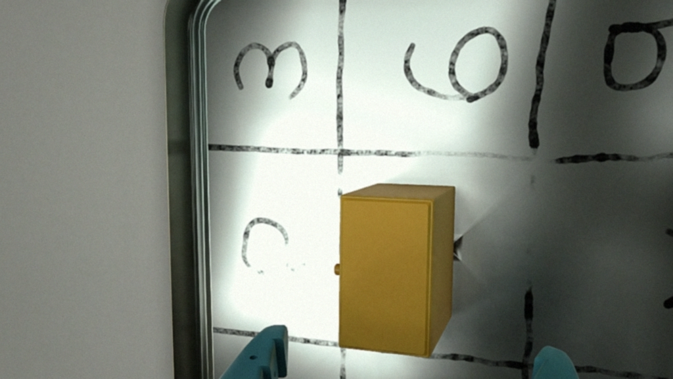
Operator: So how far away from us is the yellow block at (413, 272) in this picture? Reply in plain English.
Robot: 16.5 cm or so.
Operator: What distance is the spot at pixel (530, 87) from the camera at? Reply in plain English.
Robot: The camera is 19.1 cm from the spot at pixel (530, 87).
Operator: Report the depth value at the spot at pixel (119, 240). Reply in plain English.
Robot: Approximately 24.1 cm.
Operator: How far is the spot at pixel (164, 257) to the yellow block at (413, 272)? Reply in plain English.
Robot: Looks like 10.6 cm.
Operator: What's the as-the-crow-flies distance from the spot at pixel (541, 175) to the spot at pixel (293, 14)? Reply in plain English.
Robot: ~9.0 cm
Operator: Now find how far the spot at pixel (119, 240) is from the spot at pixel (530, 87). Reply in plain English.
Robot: Looks like 15.0 cm.
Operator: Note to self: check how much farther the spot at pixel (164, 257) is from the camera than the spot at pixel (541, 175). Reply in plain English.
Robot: Around 4.3 cm, I think.
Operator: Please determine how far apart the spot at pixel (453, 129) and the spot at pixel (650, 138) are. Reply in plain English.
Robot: approx 5.4 cm
